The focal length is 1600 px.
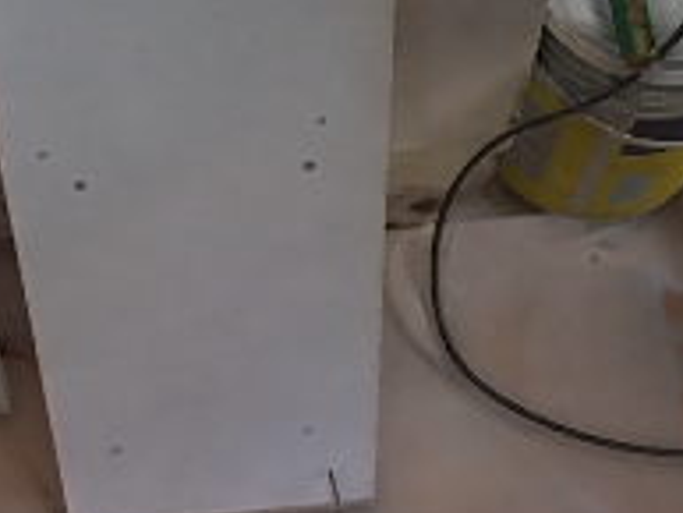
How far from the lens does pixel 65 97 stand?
2.769ft

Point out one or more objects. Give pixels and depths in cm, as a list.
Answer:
- green handled screwdriver [645, 51]: 104.9 cm
- white leaning panel [228, 199]: 91.5 cm

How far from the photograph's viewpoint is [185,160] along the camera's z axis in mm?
889

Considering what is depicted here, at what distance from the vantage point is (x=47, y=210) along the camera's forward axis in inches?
35.33

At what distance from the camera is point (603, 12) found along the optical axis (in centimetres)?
109.2

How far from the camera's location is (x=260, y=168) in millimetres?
902

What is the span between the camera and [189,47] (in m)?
0.84
